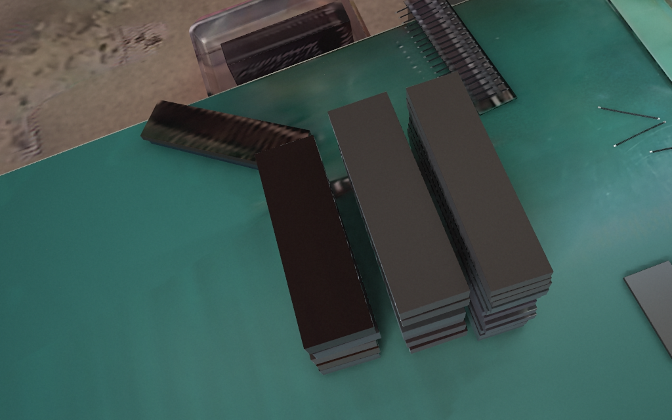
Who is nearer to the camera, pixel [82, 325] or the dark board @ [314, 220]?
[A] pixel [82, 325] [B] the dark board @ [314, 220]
[B] the dark board @ [314, 220]

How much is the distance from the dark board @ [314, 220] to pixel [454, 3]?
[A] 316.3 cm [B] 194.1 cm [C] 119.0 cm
[C] 119.0 cm

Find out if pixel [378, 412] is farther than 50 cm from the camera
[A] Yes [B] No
[A] Yes

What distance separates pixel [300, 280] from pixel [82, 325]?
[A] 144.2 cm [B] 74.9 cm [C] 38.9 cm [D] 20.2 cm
[C] 38.9 cm

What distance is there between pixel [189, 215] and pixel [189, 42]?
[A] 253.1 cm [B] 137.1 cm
[B] 137.1 cm

